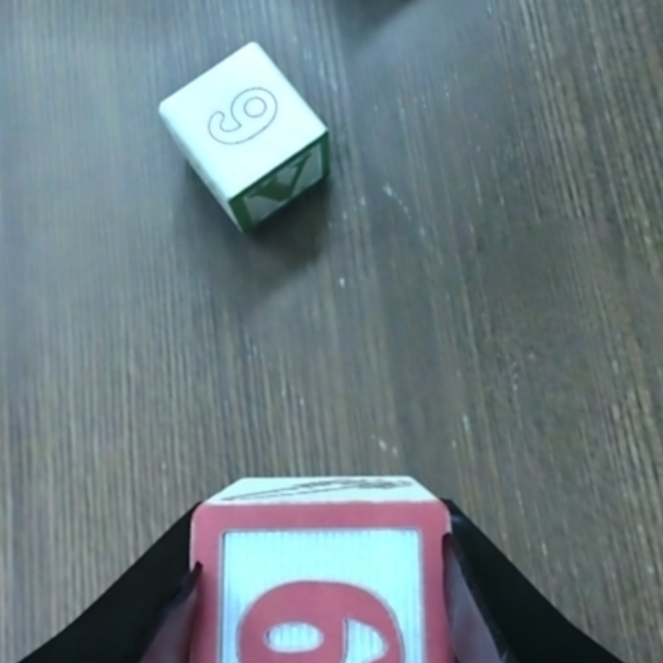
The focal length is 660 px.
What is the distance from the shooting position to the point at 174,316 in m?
0.179

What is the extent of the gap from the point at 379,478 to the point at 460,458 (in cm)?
7.6

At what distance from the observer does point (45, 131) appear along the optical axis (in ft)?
0.611

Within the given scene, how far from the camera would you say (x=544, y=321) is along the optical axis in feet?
0.582

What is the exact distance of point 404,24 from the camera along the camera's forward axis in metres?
0.190

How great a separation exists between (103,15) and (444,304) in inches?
5.21

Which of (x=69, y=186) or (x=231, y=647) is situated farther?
(x=69, y=186)

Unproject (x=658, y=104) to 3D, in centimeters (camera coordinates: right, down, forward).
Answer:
(9.5, -6.6, 18.5)

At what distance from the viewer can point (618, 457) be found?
17.3 centimetres

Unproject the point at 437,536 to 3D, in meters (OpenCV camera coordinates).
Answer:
(0.012, 0.023, 0.077)

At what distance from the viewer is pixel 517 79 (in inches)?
7.36

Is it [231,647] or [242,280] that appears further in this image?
[242,280]

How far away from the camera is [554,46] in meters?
0.188

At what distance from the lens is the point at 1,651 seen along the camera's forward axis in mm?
168

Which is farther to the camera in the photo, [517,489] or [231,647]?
[517,489]

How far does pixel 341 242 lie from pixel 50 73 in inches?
3.91

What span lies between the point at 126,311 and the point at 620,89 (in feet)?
0.506
